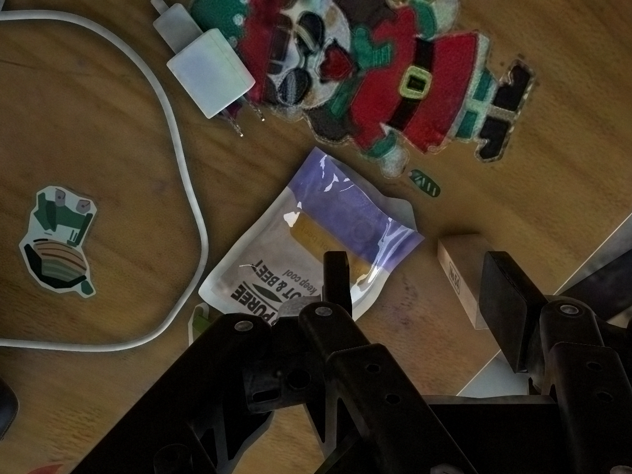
Please estimate the fingertips' distance from the white charger cable located at <3, 342>.
around 219 mm
How far from the camera would you say the white phone charger located at <214, 62> is?
around 226 mm
Are you pointing at point <322, 248> closely enough that the miss is under 25 mm?
no
Sighting down the gripper, is the white phone charger located at <214, 62> within 40 mm of that line?
no
Specify the displacement of the fingertips to point <102, 391>, resolved along the gripper's left-right, up-down and forward-back axes.
167 mm left, 134 mm down, 117 mm forward
What advance is still needed to bring the fingertips level with point <322, 248>?
around 95 mm
up or down in the cam view to aim at point <390, 88>
up
